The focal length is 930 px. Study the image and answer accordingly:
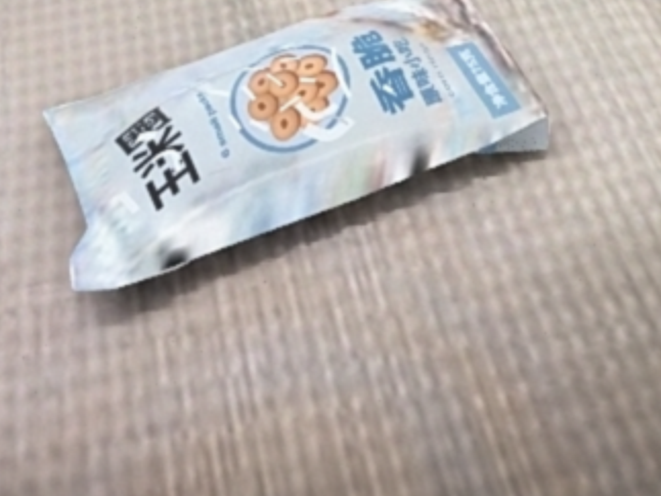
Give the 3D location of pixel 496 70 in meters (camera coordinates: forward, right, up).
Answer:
(0.368, 0.066, 0.071)

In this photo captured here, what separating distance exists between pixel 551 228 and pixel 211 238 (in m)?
0.13

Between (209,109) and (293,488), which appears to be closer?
(293,488)

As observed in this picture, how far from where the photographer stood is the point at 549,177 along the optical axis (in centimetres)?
37.1

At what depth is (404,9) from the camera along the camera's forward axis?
39.2cm

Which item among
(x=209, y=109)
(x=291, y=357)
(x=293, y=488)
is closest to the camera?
(x=293, y=488)

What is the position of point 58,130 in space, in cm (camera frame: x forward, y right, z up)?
(37.9, -11.0, 4.8)

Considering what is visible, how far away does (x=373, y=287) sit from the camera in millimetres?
346

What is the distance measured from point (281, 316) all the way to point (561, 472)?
11.0 centimetres

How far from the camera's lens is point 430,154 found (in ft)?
1.16

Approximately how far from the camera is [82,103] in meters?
0.39

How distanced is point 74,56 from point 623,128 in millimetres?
244

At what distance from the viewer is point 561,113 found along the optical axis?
38.9 cm

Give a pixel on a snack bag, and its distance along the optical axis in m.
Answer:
[224,173], 0.340 m

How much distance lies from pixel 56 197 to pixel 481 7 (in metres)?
0.21

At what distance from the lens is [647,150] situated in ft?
1.23

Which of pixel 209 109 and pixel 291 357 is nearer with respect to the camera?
pixel 291 357

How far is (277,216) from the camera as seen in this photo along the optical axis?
0.34 metres
